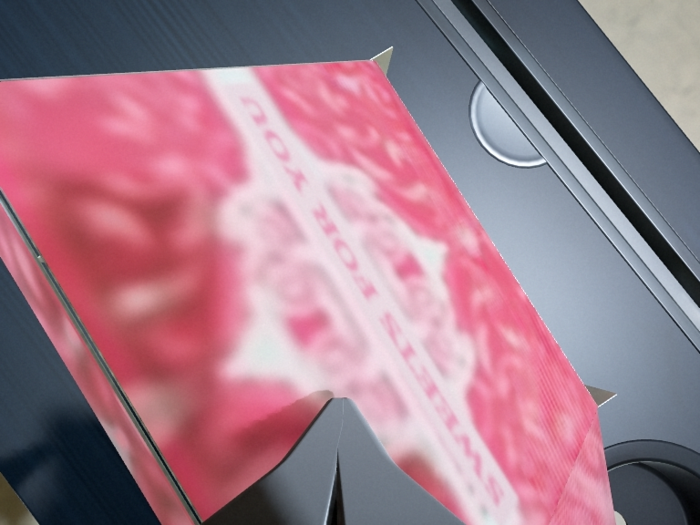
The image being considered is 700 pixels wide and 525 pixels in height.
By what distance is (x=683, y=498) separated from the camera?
31.3 centimetres

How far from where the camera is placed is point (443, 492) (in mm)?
135

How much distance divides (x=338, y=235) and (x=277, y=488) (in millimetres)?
88

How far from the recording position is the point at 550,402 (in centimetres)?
18.6

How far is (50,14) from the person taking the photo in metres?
0.29

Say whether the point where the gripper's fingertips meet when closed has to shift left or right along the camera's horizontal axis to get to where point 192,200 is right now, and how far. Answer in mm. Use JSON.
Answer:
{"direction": "left", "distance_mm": 30}

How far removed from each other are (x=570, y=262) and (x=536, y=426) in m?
0.14

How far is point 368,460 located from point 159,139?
8.0cm

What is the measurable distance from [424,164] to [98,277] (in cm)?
12.4

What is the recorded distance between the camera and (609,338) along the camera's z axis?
11.46 inches

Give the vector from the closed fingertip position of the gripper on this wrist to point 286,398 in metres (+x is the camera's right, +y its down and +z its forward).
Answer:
(-0.010, -0.005, 0.002)

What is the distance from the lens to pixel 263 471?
0.349 ft

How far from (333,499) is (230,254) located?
63 mm

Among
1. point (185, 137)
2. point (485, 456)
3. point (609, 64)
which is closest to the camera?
point (185, 137)

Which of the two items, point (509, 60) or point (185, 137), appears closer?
point (185, 137)

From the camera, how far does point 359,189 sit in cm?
16.8

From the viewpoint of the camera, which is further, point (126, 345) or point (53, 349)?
point (53, 349)

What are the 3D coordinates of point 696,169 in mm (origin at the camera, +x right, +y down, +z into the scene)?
(169, -45, 301)

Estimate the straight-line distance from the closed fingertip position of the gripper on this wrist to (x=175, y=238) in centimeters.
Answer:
4.7

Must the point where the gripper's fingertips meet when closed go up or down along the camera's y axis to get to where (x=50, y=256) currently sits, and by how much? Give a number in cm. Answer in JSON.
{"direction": "up", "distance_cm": 3.2}

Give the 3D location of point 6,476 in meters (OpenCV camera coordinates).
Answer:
(-0.151, 0.094, 0.271)

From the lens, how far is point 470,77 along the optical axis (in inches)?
11.77

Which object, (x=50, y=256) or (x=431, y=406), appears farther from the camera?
(x=431, y=406)

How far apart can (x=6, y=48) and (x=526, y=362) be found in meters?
0.27

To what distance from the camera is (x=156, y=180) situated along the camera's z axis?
0.393 ft

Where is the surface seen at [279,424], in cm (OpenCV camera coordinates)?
(-1.3, 3.0, 11.3)

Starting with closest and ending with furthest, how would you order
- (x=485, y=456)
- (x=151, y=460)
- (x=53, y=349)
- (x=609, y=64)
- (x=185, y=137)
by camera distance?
(x=151, y=460) < (x=185, y=137) < (x=485, y=456) < (x=53, y=349) < (x=609, y=64)
